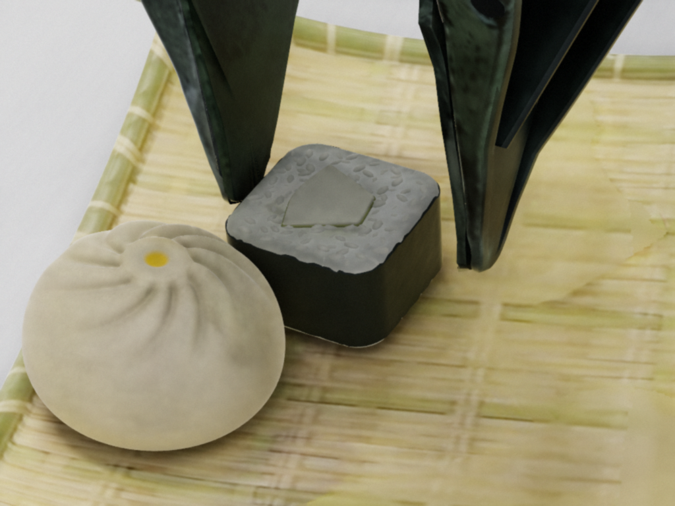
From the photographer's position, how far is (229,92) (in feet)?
1.721

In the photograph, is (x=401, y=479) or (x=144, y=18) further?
(x=144, y=18)

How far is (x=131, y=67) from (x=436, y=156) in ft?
0.346

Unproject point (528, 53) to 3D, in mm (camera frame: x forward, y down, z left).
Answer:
(492, -43, -41)

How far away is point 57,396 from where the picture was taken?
49.4 centimetres

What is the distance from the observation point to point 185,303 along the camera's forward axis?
1.607 feet

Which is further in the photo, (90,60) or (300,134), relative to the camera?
(90,60)

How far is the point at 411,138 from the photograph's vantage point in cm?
58.5

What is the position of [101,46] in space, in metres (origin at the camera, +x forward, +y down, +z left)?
(0.649, -0.058, 0.067)

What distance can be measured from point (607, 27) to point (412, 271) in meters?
0.072

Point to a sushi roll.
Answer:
(380,228)

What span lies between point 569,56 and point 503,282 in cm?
6.1

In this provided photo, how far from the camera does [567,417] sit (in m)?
0.505

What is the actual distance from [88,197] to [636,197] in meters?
0.142

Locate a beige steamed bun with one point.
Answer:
[189,366]

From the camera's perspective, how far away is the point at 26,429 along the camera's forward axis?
50.7cm

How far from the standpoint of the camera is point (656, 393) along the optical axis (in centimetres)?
50.8

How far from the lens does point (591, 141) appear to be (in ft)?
1.899

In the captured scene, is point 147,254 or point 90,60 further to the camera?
point 90,60
